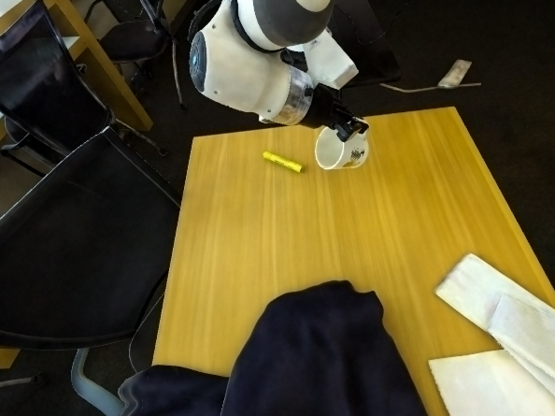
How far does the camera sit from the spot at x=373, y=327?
roughly 433 millimetres
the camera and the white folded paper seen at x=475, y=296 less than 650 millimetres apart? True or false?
true
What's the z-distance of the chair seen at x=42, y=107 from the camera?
roughly 1092 millimetres
